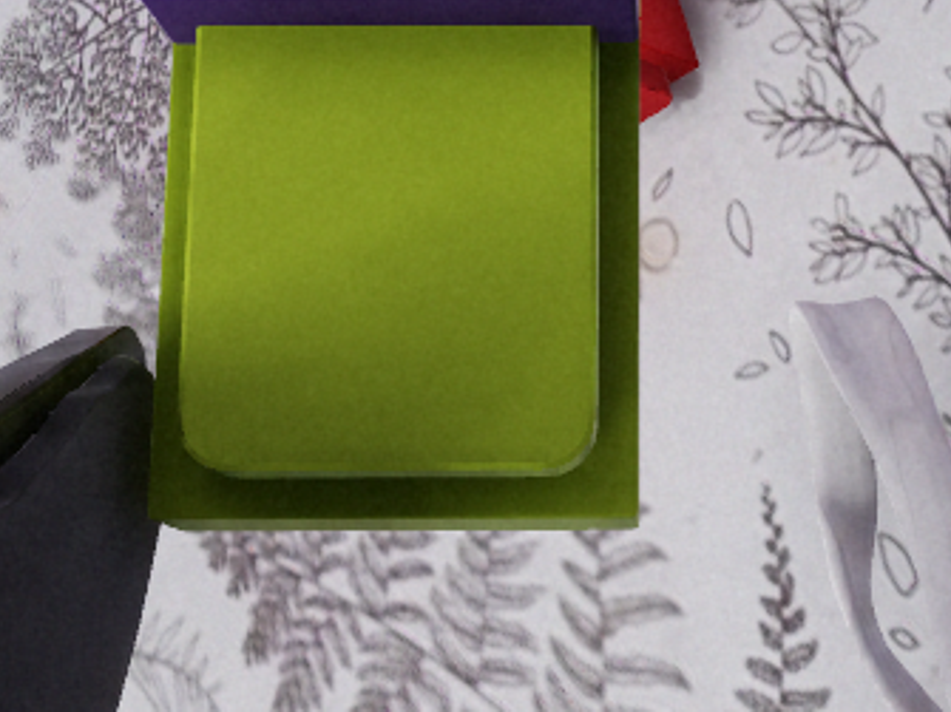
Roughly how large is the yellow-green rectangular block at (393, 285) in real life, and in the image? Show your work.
True size ≈ 3.3 cm
Edges: (393, 25), (393, 529)
Size in pixels = 529 - 25 = 504 px
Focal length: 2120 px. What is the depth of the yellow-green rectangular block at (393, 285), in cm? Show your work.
Depth = focal length · true size / size in pixels = 2120 · 3.3 / 504 = 13.9 cm
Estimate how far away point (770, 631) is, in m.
0.278
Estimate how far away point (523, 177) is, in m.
0.138
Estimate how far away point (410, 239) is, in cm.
13.7
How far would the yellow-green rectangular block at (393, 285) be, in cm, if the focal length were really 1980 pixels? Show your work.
Depth = focal length · true size / size in pixels = 1980 · 3.3 / 504 = 13.0 cm
